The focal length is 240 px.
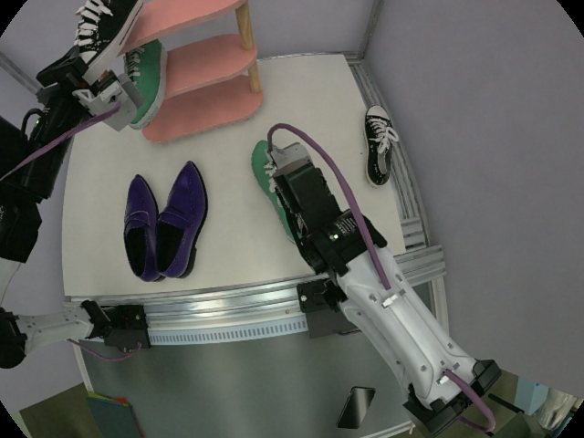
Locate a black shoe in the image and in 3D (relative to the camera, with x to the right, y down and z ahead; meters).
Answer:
(377, 125), at (0.226, -0.248, 0.567)

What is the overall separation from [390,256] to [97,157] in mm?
910

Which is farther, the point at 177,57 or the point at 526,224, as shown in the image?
the point at 177,57

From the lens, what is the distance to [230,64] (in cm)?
44.7

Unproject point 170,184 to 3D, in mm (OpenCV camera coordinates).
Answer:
(-337, -95, 593)

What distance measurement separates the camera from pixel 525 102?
0.220 metres

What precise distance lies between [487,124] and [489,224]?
0.204 metres

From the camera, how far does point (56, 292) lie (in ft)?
1.640

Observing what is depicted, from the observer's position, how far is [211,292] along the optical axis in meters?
0.543

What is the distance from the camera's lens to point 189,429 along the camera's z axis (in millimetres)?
452

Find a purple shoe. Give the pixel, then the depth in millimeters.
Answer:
(192, 189), 544 millimeters

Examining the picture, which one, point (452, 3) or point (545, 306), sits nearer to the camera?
point (545, 306)

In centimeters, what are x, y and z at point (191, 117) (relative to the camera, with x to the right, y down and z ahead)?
(-29.5, -29.8, 60.7)

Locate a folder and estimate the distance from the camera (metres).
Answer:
[116,415], 0.424 metres

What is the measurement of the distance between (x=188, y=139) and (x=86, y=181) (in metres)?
0.425

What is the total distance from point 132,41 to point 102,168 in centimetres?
50.6

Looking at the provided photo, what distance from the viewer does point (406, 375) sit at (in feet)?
0.734

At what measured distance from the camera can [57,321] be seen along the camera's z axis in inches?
10.60

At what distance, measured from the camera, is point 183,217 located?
501 mm

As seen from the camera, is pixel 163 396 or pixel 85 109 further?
pixel 163 396
